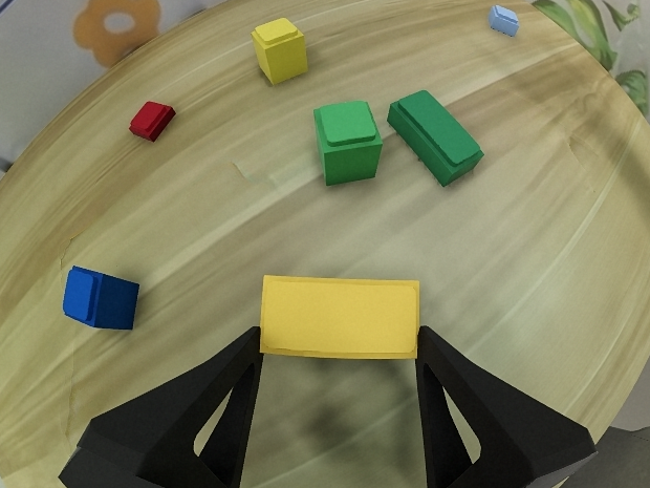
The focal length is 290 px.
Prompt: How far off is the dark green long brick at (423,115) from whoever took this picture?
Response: Around 0.166 m.

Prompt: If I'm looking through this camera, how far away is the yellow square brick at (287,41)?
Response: The depth is 0.174 m.

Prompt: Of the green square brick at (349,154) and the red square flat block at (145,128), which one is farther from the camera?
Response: The red square flat block is the more distant one.

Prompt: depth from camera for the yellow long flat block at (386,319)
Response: Looks like 0.105 m.

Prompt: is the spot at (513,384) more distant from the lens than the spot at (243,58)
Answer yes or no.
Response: no

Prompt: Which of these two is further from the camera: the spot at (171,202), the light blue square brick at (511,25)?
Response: The light blue square brick at (511,25) is further away.

